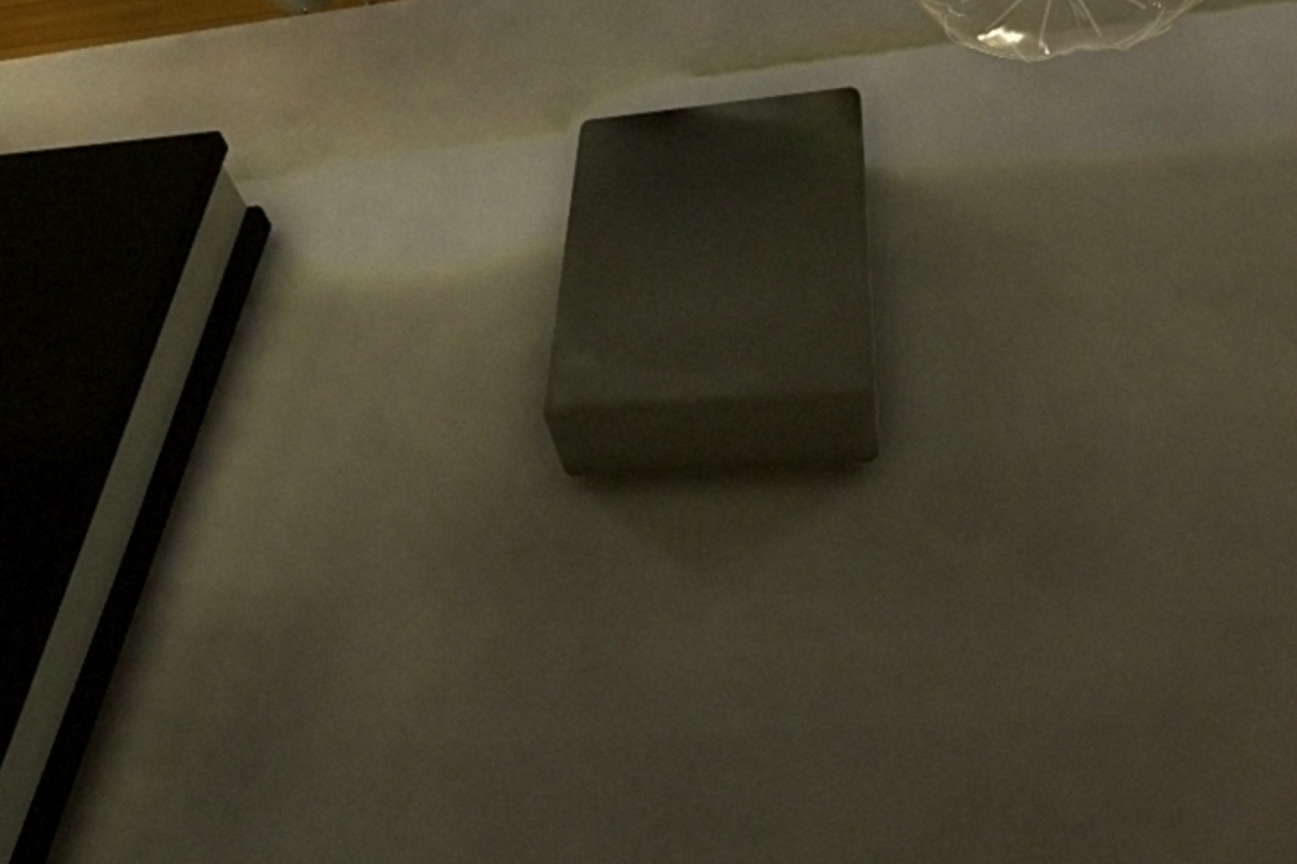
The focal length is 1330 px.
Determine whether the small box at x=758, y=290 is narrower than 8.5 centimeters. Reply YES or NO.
YES
